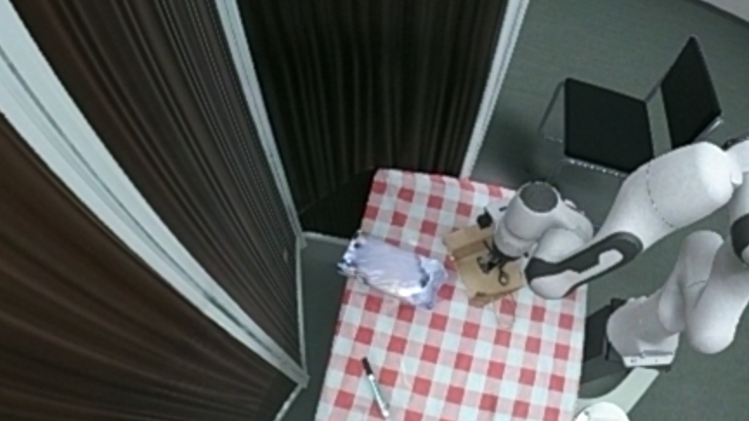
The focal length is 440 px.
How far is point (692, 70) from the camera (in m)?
1.356
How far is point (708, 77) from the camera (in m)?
1.262
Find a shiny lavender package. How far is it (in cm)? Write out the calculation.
Position in the image: (404, 271)
Opposite edges: (346, 251), (438, 288)
Size in pixels = sqrt((438 - 346)^2 + (288 - 251)^2) = 99 px
Physical size: about 24.0 cm
Depth = focal length * physical size / size in pixels = 440 * 24.0 / 99 = 106.7 cm
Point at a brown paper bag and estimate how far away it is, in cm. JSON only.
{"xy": [458, 245], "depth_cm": 112.5}
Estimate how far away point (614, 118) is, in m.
1.695
